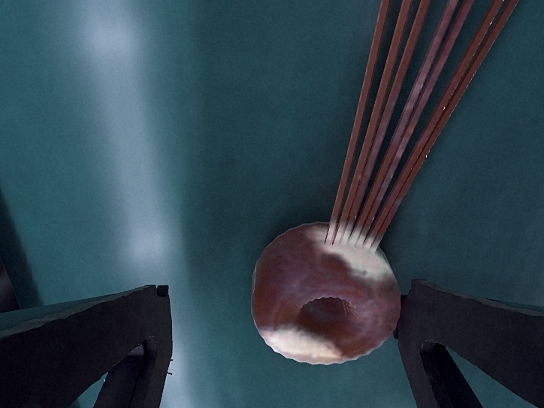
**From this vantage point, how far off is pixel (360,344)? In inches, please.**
3.0 inches

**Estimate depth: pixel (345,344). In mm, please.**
77 millimeters

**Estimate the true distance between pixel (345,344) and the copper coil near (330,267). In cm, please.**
2.2 centimeters

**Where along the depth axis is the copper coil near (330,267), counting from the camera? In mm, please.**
66 millimeters

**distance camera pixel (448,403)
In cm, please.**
5.9 centimeters

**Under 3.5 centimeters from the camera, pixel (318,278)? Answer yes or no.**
No

